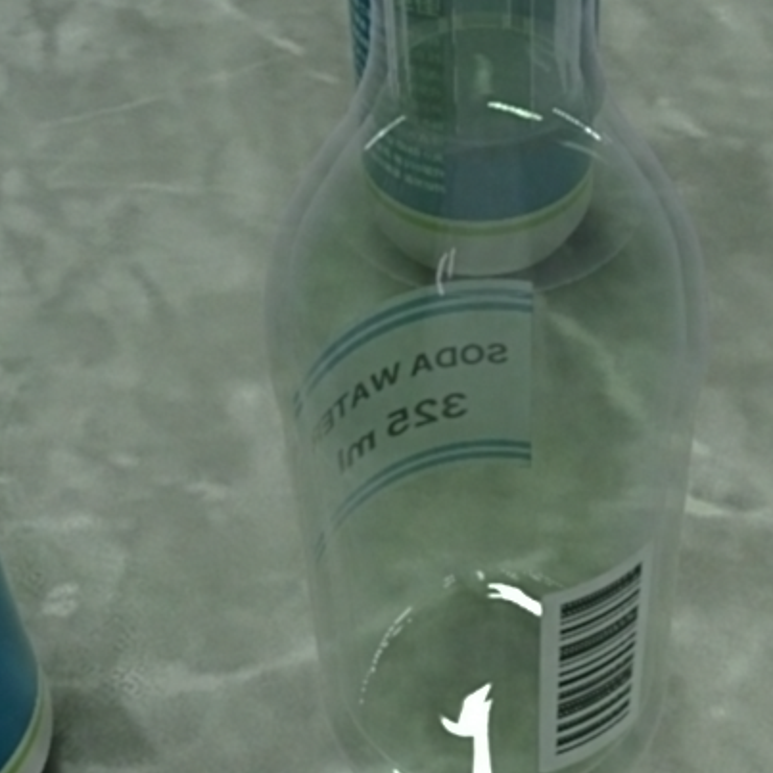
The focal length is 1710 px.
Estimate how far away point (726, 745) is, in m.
0.310
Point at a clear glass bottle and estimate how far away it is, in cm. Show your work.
Position in the image: (538, 491)
Edges: (288, 459), (690, 459)
Apparent span = 690 - 288 = 402 px
Actual span ~ 5.6 cm
Distance from the camera = focal length * actual span / apparent span = 1710 * 5.6 / 402 = 23.8 cm
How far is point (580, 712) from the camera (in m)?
0.266
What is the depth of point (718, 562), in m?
0.337
